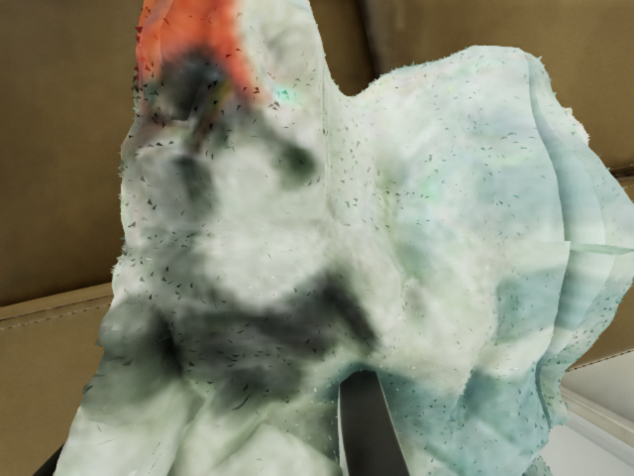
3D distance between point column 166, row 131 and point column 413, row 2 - 0.370m.
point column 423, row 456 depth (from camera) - 0.065m.
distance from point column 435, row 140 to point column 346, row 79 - 0.403m.
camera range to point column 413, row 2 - 0.322m.
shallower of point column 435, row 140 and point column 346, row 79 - Point column 435, row 140.
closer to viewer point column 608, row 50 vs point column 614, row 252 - Point column 614, row 252.
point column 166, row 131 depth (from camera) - 0.045m.
